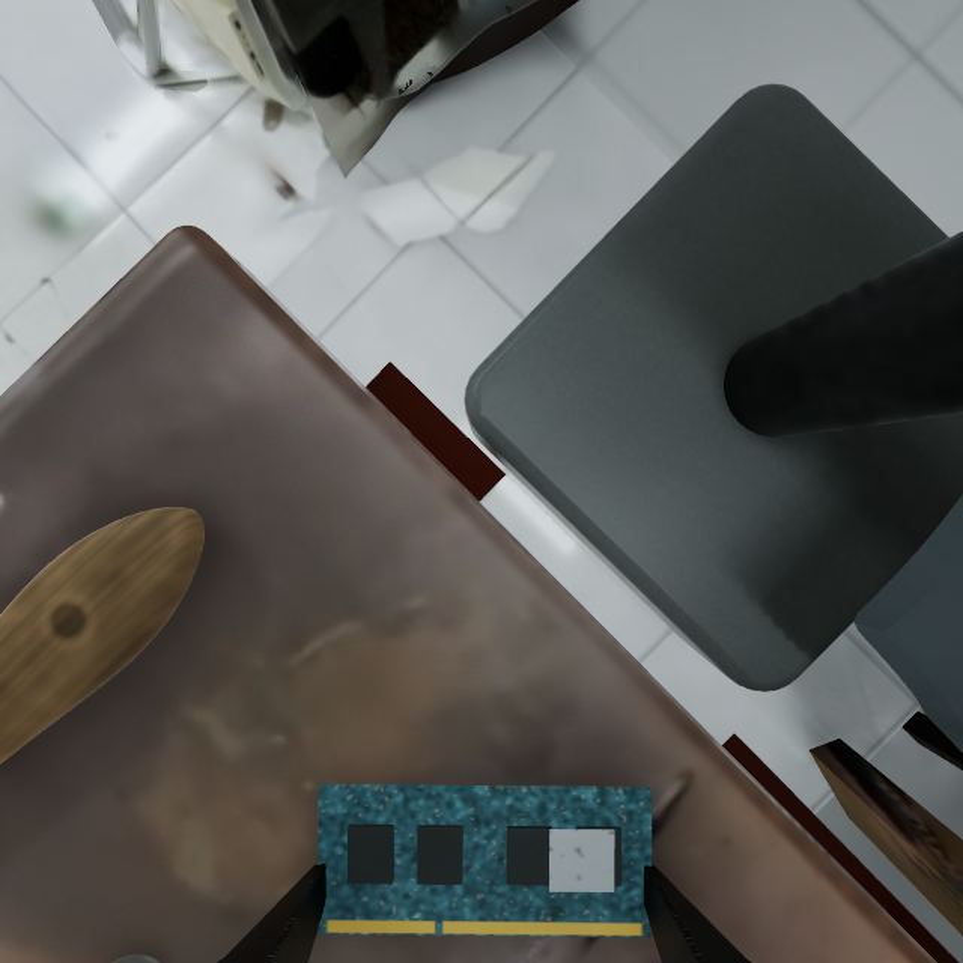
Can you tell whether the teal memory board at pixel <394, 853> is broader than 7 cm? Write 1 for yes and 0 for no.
0
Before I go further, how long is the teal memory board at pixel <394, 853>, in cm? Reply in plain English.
Estimated 6.8 cm.
